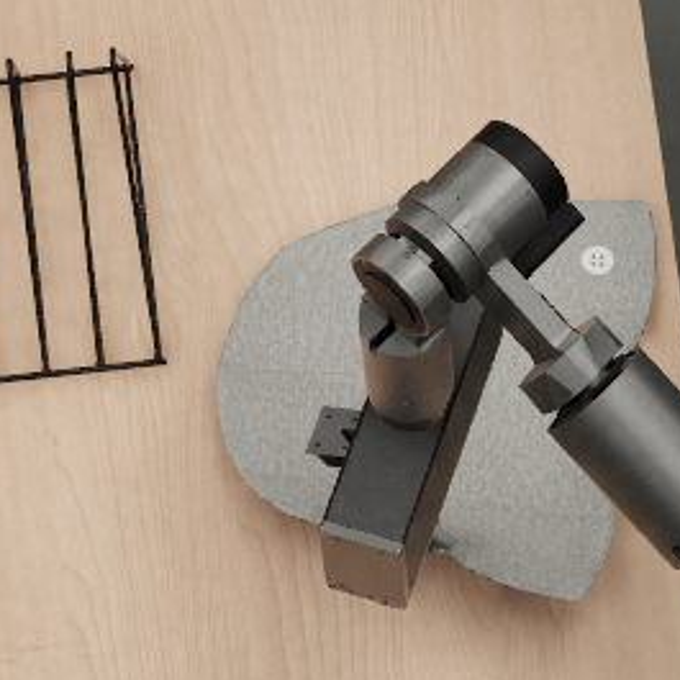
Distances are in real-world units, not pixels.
How far is the spot at (458,360) away from the spot at (378,578)? Looks like 0.4 ft.
closest to cam between the spot at (378,578) and the spot at (635,29)? the spot at (378,578)
Which is farther from the spot the photo was taken from, the spot at (219,47) or the spot at (458,360)? The more distant is the spot at (219,47).
How distant is the spot at (612,452) from the spot at (219,47)? That's roughly 1.9 ft.
